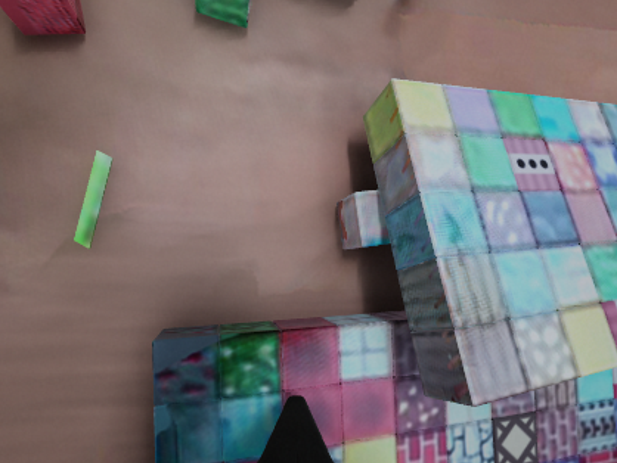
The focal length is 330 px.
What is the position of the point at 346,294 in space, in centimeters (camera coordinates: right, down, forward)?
(1.5, 2.7, 13.7)

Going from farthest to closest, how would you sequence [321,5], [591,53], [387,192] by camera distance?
[591,53] > [321,5] > [387,192]

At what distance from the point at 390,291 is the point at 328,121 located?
7.6 centimetres

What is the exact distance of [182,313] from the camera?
0.391 feet

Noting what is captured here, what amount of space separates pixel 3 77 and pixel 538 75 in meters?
0.23

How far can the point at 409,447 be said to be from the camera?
0.12 meters

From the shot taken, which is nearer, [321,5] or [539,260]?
[539,260]

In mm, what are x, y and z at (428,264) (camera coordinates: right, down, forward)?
(34, 11, 99)

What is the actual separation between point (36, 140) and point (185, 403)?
103 millimetres

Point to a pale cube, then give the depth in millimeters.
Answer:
[353, 214], 124 millimeters

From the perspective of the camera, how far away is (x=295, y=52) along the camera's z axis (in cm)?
14.2

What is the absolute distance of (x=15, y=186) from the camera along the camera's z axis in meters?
0.11

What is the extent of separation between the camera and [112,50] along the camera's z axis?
123 millimetres

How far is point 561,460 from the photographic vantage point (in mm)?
133

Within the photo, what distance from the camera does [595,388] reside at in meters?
0.14

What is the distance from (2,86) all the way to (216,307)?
0.11 metres

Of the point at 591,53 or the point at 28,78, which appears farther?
the point at 591,53

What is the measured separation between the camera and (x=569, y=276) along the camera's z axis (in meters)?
0.11
